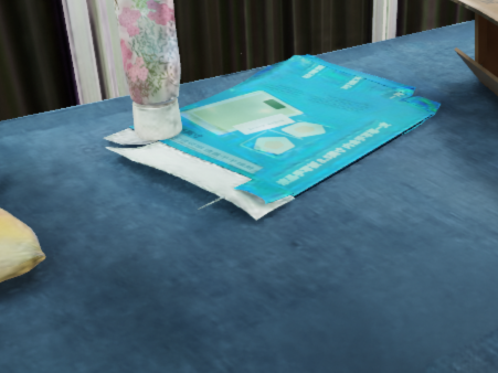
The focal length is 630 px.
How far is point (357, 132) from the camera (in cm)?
42.6
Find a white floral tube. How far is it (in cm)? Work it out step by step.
Position in the image: (156, 56)
Edges: (118, 28), (175, 24)
Span in pixels = sqrt((175 - 118)^2 + (28 - 24)^2) = 57 px
Actual span ≈ 3.8 cm
Distance = focal length * actual span / span in pixels = 630 * 3.8 / 57 = 42.0 cm
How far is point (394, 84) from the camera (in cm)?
50.8
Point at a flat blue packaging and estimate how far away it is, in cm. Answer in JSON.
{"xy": [297, 129], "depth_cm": 43.6}
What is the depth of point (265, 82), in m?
0.528
